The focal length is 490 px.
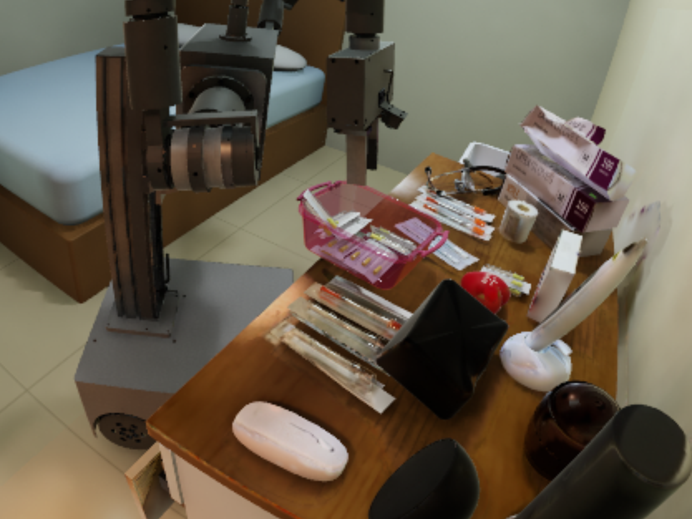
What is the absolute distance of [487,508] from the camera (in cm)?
42.7

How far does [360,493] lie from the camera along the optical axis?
42.5 cm

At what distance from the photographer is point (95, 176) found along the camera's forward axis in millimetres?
1559

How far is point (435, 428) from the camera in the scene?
500 millimetres

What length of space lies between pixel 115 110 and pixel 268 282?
2.490 feet

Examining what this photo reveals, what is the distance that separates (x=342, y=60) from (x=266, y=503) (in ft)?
1.48

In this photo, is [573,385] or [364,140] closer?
[573,385]

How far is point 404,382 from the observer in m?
0.50

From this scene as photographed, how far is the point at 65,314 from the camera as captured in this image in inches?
65.05

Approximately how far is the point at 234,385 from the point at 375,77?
1.252ft

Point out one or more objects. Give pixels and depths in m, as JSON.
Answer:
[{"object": "black slab", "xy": [419, 358], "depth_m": 0.472}, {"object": "syringe packet", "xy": [359, 342], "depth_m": 0.556}, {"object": "white stand", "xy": [553, 358], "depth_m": 0.564}, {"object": "glove box", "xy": [551, 133], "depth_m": 0.840}, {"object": "black cylinder speaker", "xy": [629, 493], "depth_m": 0.256}]

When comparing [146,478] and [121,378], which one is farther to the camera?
[121,378]

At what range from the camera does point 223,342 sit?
4.271ft

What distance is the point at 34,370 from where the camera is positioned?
1417 millimetres

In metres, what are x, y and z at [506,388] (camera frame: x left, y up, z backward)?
(-0.193, -0.158, -0.562)

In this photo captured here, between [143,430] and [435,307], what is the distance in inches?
40.90

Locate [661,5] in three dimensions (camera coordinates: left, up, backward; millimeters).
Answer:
(-1032, 812, -1227)

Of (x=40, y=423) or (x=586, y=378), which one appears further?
(x=40, y=423)
